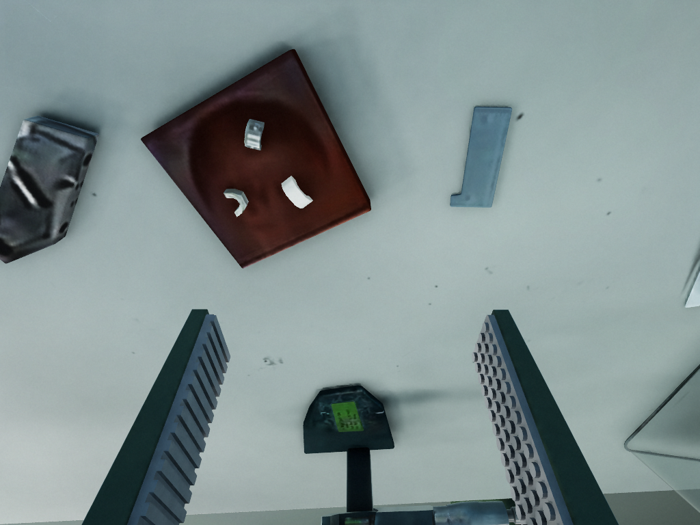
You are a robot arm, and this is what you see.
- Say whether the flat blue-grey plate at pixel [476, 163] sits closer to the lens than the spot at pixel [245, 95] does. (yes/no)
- no
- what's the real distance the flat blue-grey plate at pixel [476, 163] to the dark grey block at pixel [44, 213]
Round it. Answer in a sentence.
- They're about 11in apart.
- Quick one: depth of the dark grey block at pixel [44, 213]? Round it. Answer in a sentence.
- It's about 10in away.
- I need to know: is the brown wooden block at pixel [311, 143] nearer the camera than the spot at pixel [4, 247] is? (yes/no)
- yes
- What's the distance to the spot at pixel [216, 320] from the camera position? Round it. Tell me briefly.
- Estimated at 5in.
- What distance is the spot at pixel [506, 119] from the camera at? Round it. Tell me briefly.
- About 9in.
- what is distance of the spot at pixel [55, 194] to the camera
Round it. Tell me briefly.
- Estimated at 10in.
